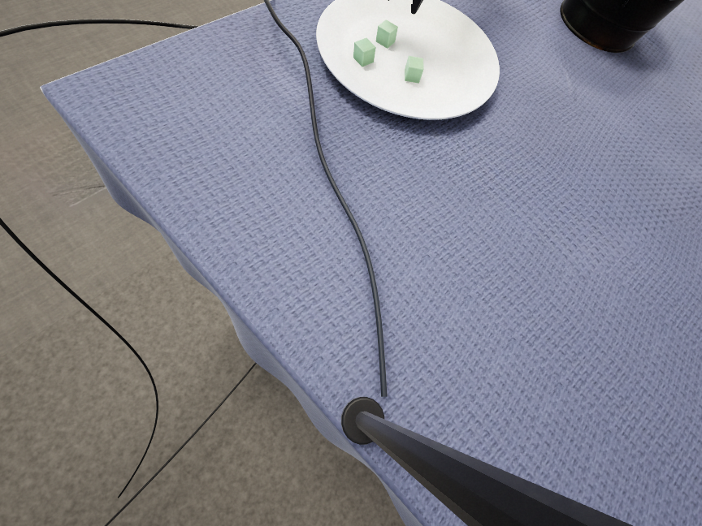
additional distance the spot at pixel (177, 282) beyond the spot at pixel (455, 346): 0.73 m
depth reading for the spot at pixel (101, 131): 0.34 m
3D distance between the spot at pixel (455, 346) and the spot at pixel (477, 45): 0.43 m
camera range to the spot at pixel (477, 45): 0.45 m
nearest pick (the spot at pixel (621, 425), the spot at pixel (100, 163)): The spot at pixel (621, 425)
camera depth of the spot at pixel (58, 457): 0.82 m
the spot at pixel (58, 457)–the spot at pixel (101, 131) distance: 0.93 m
